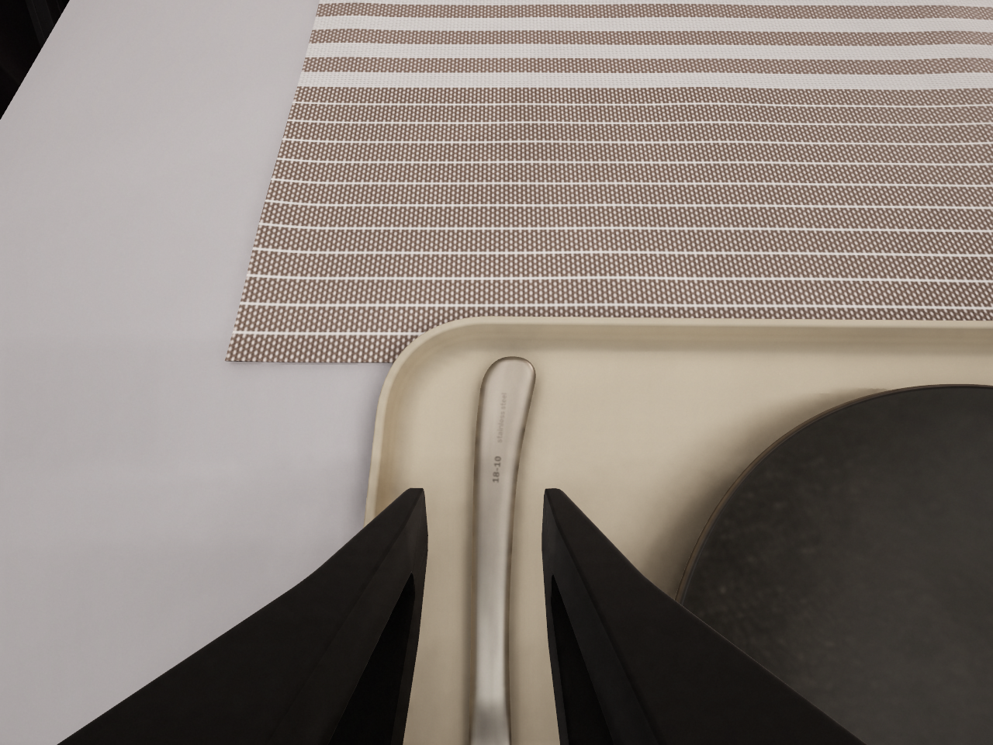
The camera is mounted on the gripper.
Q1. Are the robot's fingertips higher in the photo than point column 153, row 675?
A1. yes

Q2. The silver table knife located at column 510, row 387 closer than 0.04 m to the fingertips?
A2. no

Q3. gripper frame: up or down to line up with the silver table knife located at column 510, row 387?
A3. down

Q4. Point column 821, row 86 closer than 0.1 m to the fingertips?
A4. no

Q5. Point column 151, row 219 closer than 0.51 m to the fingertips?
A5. yes

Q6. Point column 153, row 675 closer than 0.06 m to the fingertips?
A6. no

